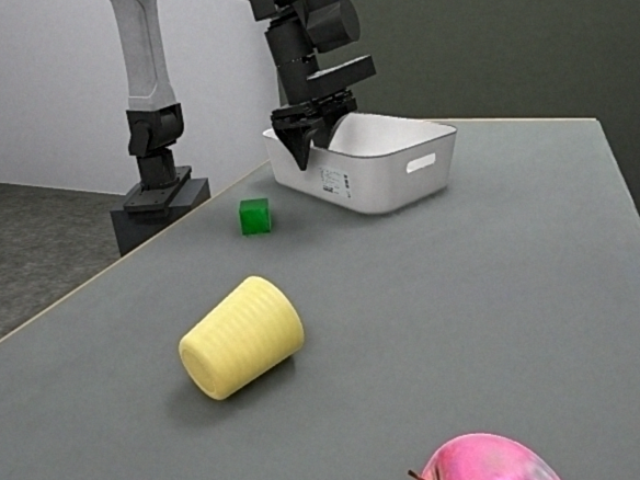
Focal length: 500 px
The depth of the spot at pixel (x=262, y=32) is 226.8 cm.
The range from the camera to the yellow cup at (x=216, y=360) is 38.3 cm.
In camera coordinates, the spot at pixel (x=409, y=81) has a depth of 200.2 cm.
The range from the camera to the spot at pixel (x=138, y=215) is 80.6 cm.
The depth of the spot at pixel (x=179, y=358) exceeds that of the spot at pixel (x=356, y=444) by 9.5 cm.
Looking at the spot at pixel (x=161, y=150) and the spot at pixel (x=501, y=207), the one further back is the spot at pixel (x=161, y=150).
